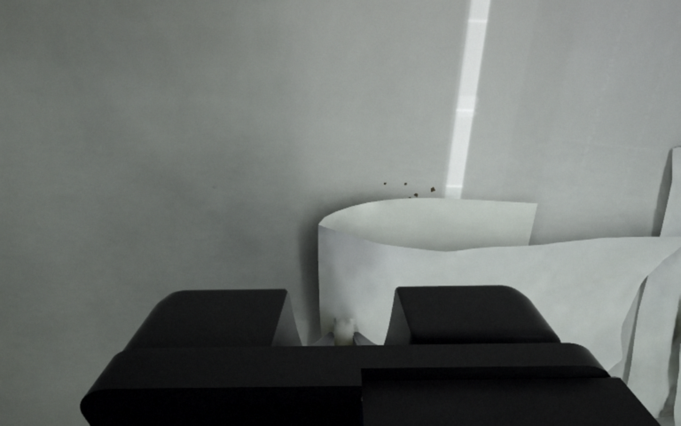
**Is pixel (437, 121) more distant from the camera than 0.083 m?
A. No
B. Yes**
B

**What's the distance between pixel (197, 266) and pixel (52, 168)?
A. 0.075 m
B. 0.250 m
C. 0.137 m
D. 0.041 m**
A

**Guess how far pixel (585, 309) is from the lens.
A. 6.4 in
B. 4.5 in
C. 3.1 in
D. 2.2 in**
A

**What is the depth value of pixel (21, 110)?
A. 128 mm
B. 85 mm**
A

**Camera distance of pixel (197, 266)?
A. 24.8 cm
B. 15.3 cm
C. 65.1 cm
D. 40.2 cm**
B

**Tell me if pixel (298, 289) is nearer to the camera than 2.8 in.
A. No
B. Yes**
A

